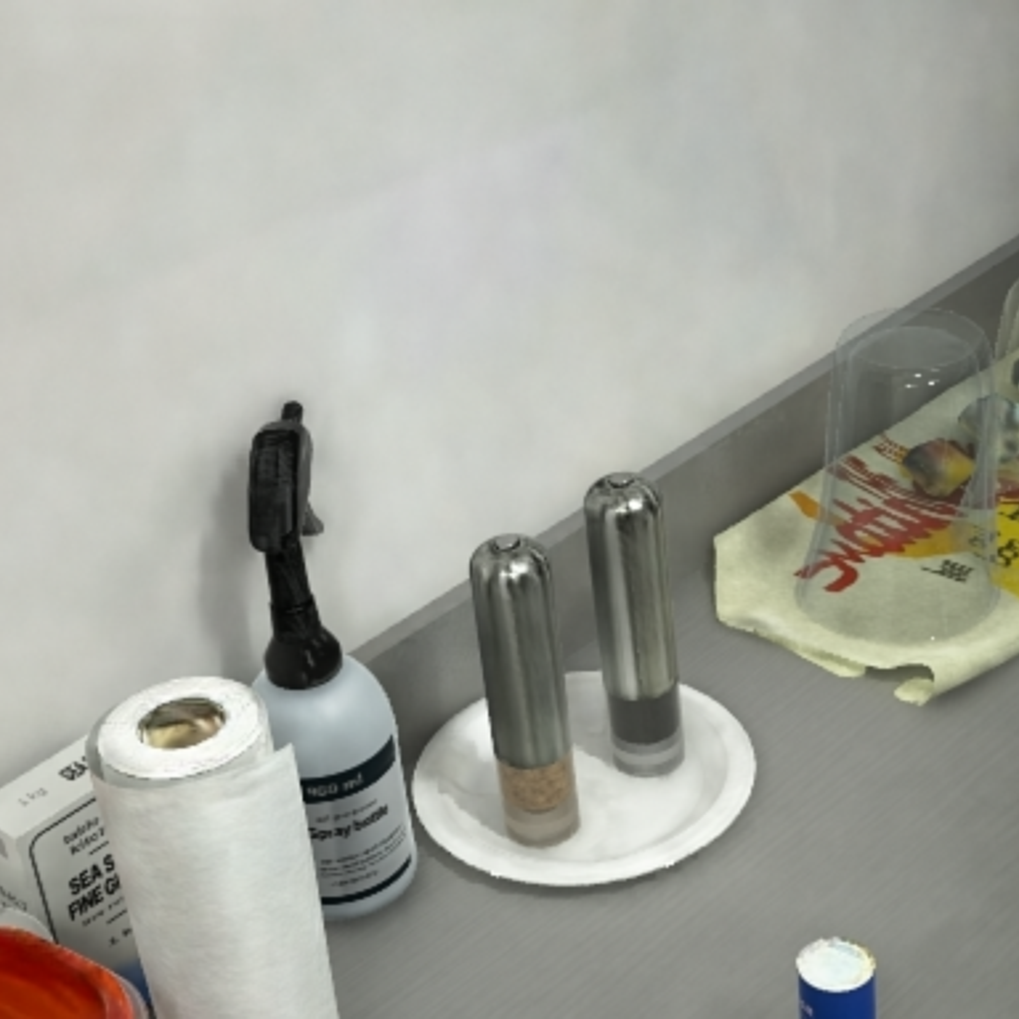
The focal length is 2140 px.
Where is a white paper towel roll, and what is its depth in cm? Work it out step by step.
Location: (197, 773)
Edges: (119, 876), (310, 838)
Span in pixels = √((310 − 119)² + (876 − 838)²) = 195 px
Actual span ≈ 9.5 cm
Depth = focal length × actual span / span in pixels = 2140 × 9.5 / 195 = 104.3 cm
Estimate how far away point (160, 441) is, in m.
1.242
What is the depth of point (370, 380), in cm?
134.8
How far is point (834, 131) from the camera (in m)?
1.615
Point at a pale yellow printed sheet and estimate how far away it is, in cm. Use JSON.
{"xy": [768, 550], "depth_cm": 162.0}
